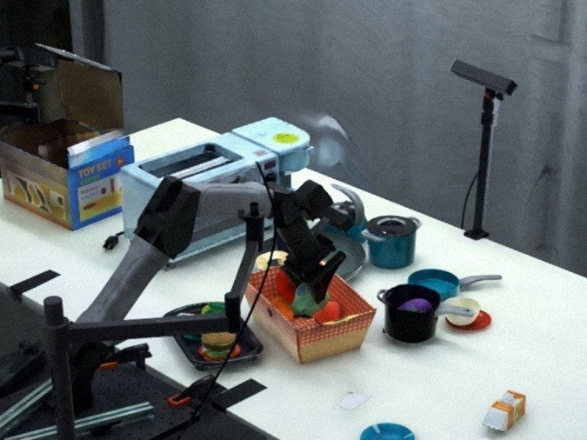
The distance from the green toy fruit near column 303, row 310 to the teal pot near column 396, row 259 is 0.41 meters.
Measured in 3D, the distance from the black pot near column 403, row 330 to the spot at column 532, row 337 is 0.27 meters.
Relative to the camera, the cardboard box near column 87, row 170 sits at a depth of 3.43 meters.
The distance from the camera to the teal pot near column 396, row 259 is 3.23 meters.
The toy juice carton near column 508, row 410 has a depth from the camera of 2.64 meters.
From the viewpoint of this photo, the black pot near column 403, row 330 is 2.92 meters away.
